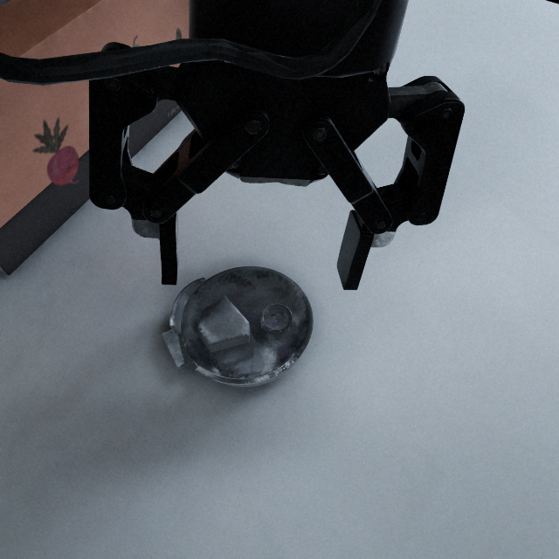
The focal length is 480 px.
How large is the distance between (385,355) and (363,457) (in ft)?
0.217

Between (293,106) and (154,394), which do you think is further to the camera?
(154,394)

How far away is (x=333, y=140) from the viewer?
0.184 m

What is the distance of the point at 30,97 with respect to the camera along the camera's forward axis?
27.7 cm

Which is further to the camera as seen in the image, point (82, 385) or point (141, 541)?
point (82, 385)

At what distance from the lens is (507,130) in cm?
42.6

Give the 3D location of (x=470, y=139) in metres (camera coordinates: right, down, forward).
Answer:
(0.167, -0.123, 0.418)

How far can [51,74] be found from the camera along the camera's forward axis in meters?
0.093

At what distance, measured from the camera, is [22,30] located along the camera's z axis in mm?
269

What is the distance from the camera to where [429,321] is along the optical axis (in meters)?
0.321

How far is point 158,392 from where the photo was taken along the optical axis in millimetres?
288

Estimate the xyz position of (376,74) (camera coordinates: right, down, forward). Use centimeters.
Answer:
(3.6, -7.6, 17.6)

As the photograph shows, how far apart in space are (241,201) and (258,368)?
0.466ft

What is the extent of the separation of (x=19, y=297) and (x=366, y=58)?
0.896ft

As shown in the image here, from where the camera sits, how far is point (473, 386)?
298mm

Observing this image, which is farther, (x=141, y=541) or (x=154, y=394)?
(x=154, y=394)

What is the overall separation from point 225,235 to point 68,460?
0.580ft

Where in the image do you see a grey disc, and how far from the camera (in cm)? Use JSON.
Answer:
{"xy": [236, 304], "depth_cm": 30.9}
